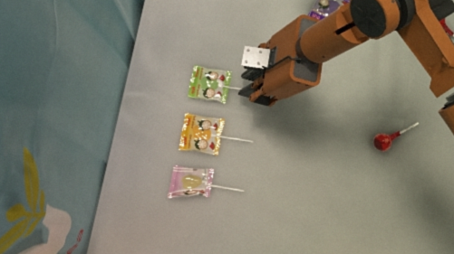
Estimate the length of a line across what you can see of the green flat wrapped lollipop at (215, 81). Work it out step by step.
True size: about 5.0 cm
Edges: (212, 100), (218, 69)
Size in the image = sqrt((218 - 212)^2 + (100 - 69)^2) = 32 px
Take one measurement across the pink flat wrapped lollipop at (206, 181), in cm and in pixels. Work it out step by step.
True size: about 3.9 cm
Edges: (206, 169), (206, 195)
Size in the image = 195 - 169 = 26 px
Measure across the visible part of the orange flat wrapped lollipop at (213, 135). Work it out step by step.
True size: about 10.9 cm
Edges: (182, 131), (252, 141)
Size in the image = sqrt((252 - 182)^2 + (141 - 131)^2) = 71 px
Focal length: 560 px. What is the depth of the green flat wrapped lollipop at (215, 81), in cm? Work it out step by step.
Depth = focal length * true size / size in the image = 560 * 5.0 / 32 = 87.5 cm
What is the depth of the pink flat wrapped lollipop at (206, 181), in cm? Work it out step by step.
Depth = focal length * true size / size in the image = 560 * 3.9 / 26 = 84.0 cm
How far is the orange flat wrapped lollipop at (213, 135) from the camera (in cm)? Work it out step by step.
Depth = focal length * true size / size in the image = 560 * 10.9 / 71 = 86.0 cm
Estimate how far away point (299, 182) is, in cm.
82.3
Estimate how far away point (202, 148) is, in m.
0.83
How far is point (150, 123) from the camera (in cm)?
85.8
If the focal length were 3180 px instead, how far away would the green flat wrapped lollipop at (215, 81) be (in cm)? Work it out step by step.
Depth = focal length * true size / size in the image = 3180 * 5.0 / 32 = 496.9 cm
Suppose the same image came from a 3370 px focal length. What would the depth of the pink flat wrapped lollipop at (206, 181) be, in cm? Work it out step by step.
Depth = focal length * true size / size in the image = 3370 * 3.9 / 26 = 505.5 cm
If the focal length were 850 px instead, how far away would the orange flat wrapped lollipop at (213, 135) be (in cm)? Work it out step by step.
Depth = focal length * true size / size in the image = 850 * 10.9 / 71 = 130.5 cm
